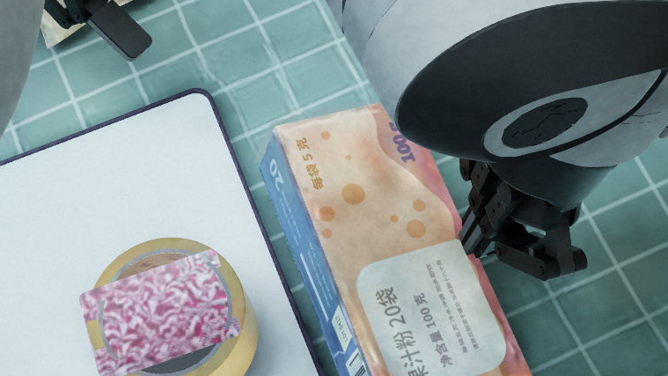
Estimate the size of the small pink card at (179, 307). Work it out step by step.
Physical size ≈ 7.5 cm
Opposite edges: (104, 333), (225, 292)
Size in pixels = √((225 − 104)² + (333 − 292)²) = 128 px
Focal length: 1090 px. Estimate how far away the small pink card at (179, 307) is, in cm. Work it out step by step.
Distance from the camera = focal length × physical size ÷ size in pixels = 1090 × 7.5 ÷ 128 = 63.9 cm
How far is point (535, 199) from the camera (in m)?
0.561
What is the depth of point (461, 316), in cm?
64.6
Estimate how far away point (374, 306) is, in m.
0.633
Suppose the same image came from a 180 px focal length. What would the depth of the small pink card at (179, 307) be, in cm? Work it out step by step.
Distance from the camera = focal length × physical size ÷ size in pixels = 180 × 7.5 ÷ 128 = 10.5 cm
